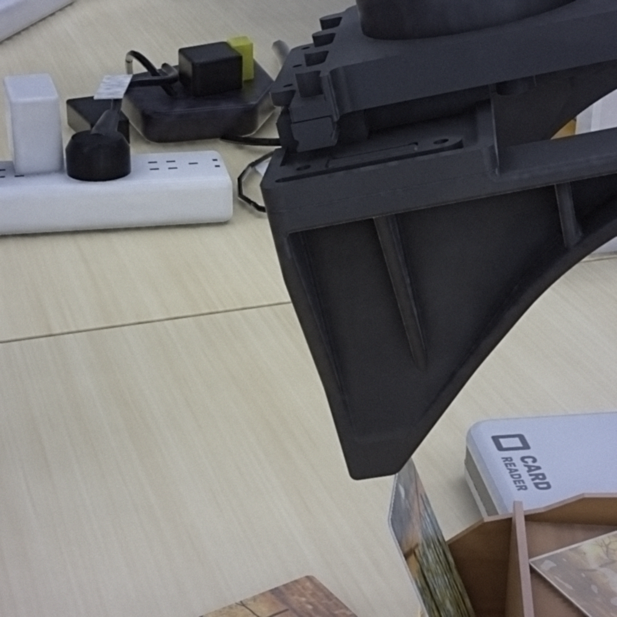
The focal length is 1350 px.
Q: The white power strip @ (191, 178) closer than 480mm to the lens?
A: Nope
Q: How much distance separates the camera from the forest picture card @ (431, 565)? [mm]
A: It's about 380mm away.
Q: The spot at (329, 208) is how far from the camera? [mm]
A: The spot at (329, 208) sits about 282mm away.
